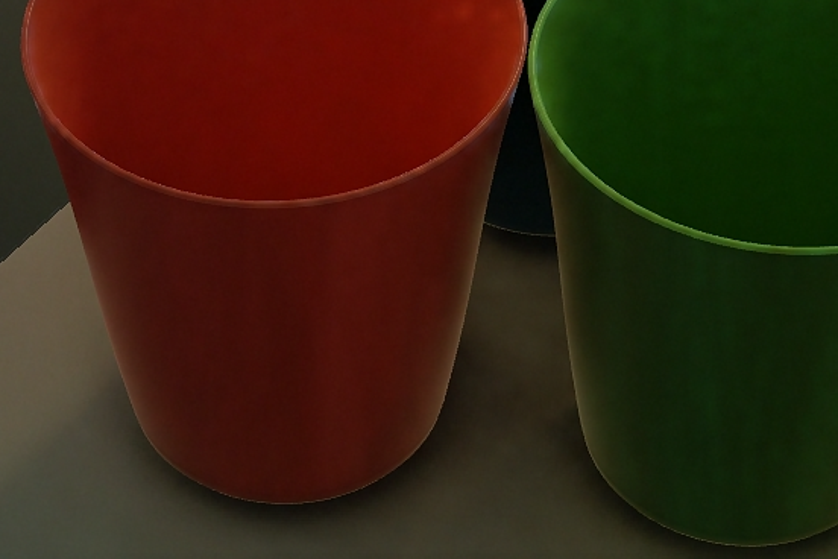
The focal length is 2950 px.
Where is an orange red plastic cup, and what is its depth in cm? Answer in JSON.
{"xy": [264, 75], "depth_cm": 50.4}
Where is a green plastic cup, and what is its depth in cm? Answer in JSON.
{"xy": [734, 47], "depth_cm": 49.2}
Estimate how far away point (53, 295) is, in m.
0.53
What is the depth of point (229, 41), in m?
0.50
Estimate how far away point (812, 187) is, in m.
0.51
